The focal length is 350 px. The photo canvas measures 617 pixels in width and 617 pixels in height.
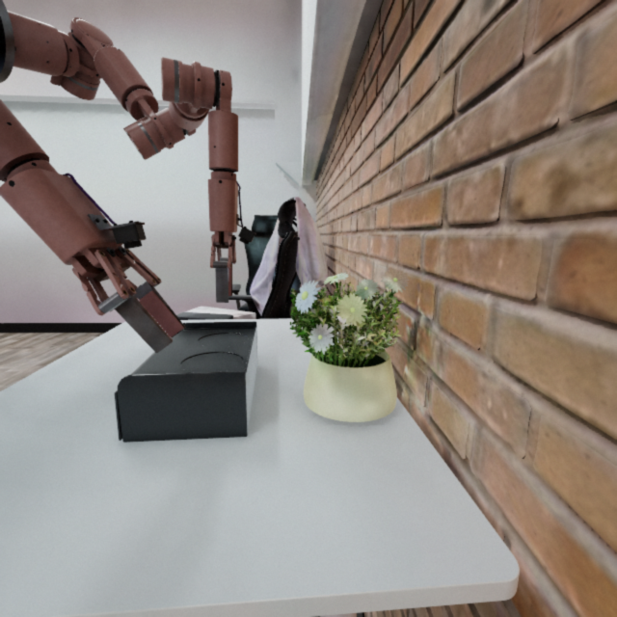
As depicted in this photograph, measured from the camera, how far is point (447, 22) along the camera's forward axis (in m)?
0.418

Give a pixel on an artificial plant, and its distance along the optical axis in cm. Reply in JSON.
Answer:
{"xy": [355, 392], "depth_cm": 43.4}

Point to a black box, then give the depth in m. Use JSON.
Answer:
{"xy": [218, 357], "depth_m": 0.491}

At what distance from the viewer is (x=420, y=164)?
49.0cm

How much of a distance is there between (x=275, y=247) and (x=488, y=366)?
4.776 feet

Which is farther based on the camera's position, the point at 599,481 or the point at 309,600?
the point at 309,600

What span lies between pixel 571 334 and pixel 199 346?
1.497ft

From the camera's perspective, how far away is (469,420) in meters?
0.346

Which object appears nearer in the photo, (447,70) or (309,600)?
(309,600)

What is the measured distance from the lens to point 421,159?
1.596ft

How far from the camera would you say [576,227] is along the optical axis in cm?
21.8

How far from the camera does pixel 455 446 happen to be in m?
0.376

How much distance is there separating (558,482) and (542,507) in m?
0.029

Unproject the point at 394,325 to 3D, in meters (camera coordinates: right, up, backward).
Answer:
(0.113, -0.022, -0.459)

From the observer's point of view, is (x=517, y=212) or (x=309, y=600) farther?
(x=517, y=212)

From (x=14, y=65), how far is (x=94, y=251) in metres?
0.682

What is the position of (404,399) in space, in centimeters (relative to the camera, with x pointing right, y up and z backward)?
(15.1, -14.4, -55.4)

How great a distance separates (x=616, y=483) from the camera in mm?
188

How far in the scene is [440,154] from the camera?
1.389ft
